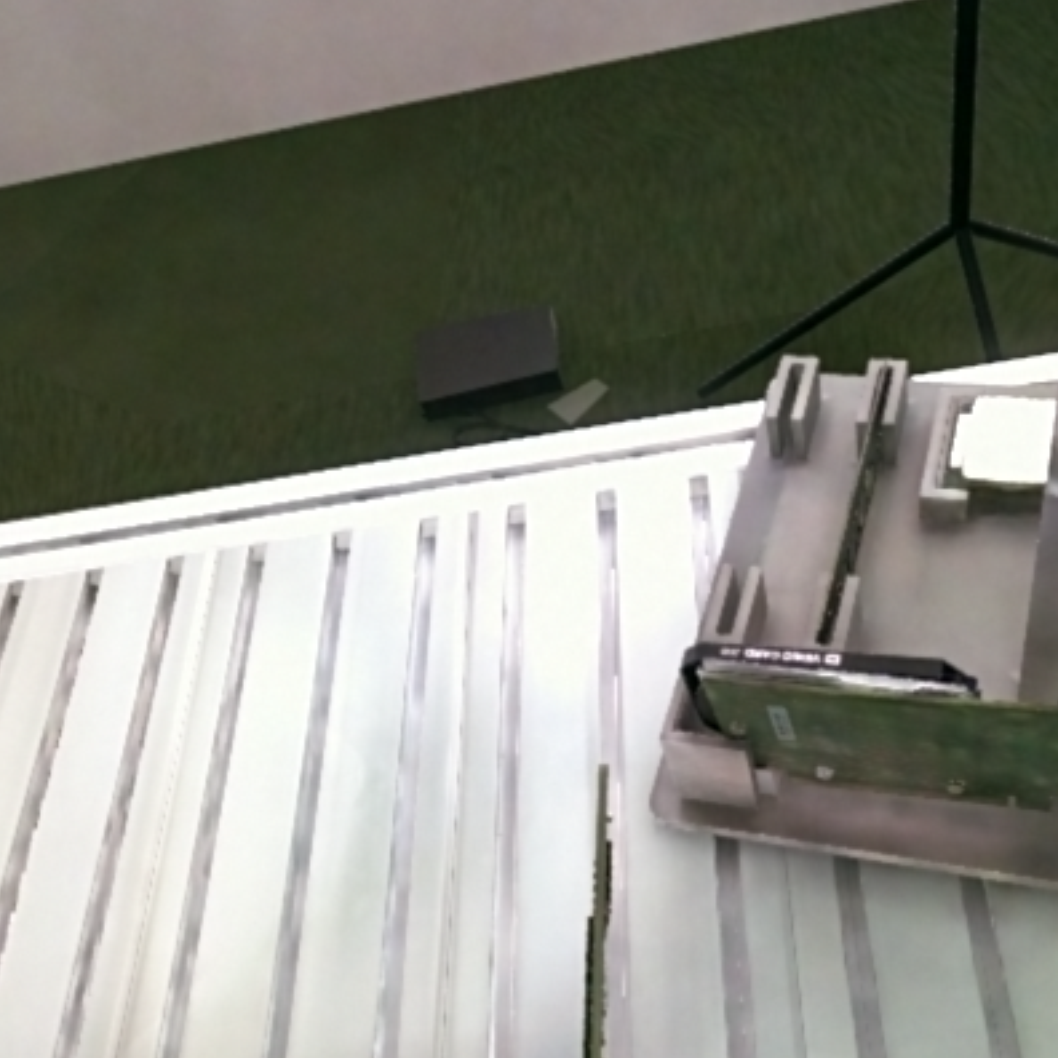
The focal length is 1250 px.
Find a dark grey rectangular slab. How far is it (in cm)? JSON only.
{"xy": [482, 351], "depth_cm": 181.3}
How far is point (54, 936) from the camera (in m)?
0.47
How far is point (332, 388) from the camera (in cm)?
189.7
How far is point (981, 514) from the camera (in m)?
0.49
